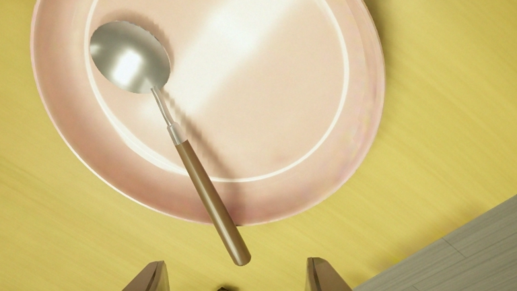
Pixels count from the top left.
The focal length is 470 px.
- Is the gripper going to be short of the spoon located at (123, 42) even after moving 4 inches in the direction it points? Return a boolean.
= True
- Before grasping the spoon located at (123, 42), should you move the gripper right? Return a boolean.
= False
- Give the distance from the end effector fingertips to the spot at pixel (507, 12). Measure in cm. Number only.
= 23.6
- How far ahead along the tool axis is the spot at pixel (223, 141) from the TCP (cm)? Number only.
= 21.7
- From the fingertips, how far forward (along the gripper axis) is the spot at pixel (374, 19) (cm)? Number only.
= 19.5
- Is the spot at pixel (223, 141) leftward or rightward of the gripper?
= left
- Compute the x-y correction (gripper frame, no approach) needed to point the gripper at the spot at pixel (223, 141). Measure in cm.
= left: 1.2, down: 7.8
